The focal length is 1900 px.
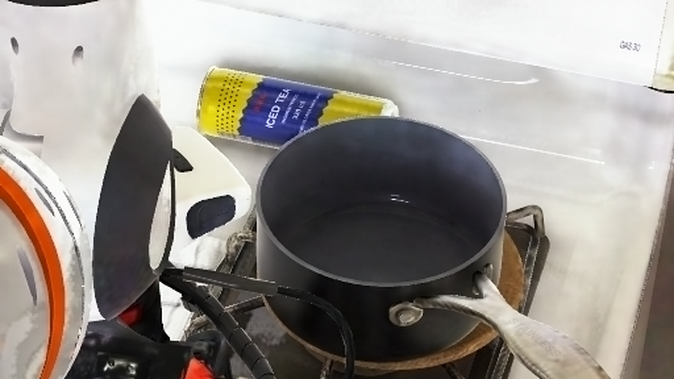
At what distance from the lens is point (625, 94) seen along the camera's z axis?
1398mm

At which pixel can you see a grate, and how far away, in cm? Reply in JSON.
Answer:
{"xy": [532, 209], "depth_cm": 137.8}

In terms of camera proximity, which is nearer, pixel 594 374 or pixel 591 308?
pixel 594 374

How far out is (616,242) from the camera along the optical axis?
138.8 cm

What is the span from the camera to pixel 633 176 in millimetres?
1425

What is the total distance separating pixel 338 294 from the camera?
1.199m

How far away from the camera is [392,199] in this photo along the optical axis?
1.349m

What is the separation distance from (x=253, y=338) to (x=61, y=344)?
78.2cm

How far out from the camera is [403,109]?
146.3 centimetres

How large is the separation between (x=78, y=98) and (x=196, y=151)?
177mm

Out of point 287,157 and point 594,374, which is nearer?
point 594,374

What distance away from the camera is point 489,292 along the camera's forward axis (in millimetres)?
1173

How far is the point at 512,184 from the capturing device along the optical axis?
1.447m

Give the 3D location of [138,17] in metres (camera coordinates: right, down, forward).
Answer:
(-0.092, -0.080, 0.882)

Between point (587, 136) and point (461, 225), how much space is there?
158 mm

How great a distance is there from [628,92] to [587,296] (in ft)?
0.517

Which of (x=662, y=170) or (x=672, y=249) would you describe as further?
(x=672, y=249)

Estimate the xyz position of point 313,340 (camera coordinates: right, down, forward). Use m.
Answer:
(-0.015, 0.098, 1.237)

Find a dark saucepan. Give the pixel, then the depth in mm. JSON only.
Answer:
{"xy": [377, 202], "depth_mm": 1350}
